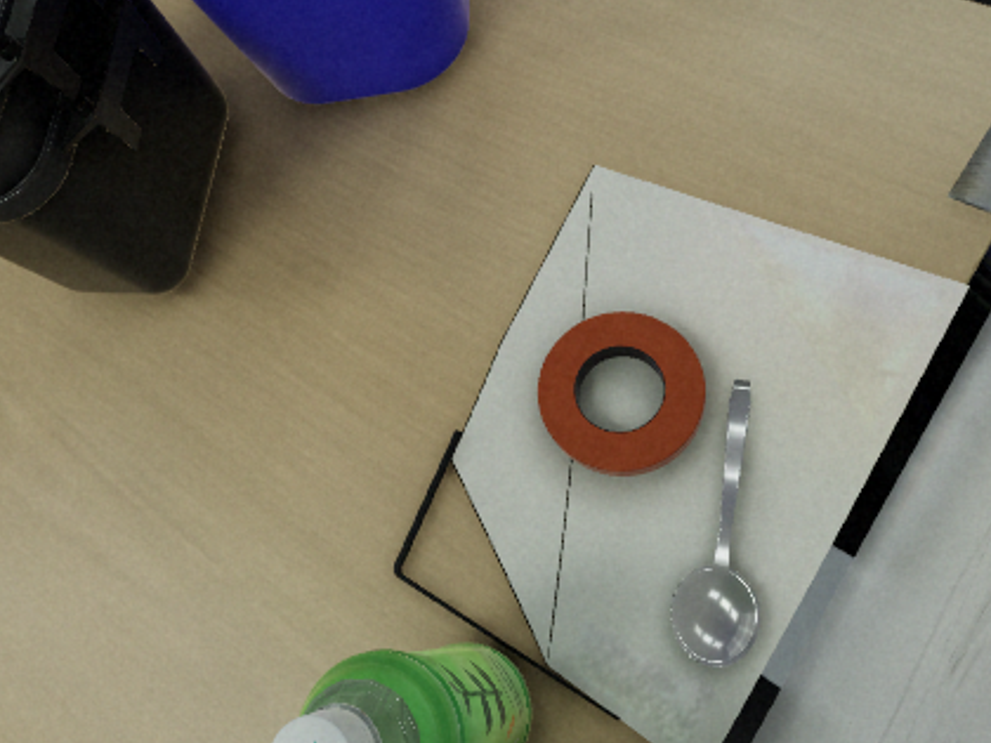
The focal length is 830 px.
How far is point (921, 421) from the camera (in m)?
1.117
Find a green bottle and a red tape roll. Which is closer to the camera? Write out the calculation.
Green bottle: pixel (421, 722), depth ~ 28.9 cm
Red tape roll: pixel (683, 397), depth ~ 44.7 cm
Depths: 28.9 < 44.7
Closer: green bottle
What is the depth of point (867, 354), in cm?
44.7
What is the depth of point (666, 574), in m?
0.438
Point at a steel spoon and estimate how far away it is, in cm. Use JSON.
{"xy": [699, 626], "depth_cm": 42.3}
